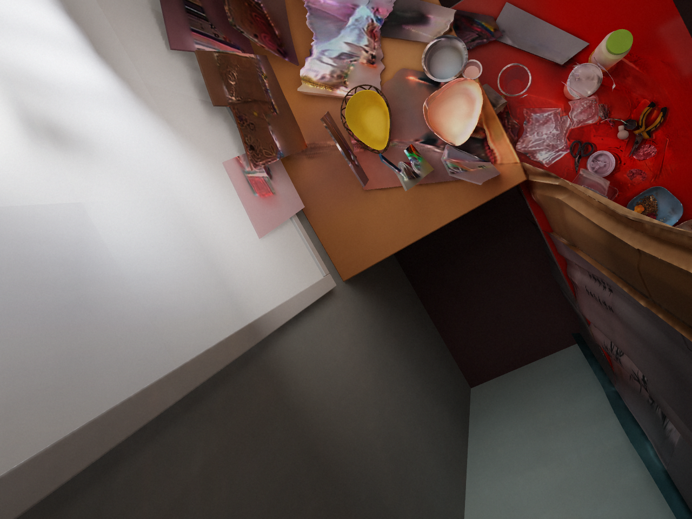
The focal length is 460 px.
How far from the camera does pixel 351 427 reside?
1162 millimetres

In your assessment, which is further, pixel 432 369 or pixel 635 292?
pixel 432 369

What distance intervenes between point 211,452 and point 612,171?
1.370 m

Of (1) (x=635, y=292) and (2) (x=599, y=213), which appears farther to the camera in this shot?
(2) (x=599, y=213)

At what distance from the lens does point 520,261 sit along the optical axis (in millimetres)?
2264

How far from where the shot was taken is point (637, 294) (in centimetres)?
69.4

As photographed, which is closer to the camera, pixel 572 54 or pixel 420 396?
pixel 572 54

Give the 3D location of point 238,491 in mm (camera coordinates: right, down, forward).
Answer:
(-174, 375, 750)

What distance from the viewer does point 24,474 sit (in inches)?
19.01

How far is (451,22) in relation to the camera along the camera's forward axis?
4.466 feet

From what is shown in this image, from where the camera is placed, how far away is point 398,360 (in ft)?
5.581

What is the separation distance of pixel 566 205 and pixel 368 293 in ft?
2.831

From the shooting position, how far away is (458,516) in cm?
146.5

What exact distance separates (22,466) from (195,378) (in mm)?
288

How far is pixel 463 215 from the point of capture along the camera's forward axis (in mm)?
2304

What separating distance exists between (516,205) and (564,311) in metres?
0.567

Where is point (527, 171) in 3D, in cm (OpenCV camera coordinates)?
(54.3, -26.2, 138.6)

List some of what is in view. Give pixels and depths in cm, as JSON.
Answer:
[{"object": "teal fabric", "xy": [643, 440], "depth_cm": 118.7}, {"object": "peach dish", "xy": [459, 110], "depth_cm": 139.9}, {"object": "wire basket", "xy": [371, 112], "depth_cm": 145.0}, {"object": "grey rectangular slab", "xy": [537, 30], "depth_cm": 142.5}]
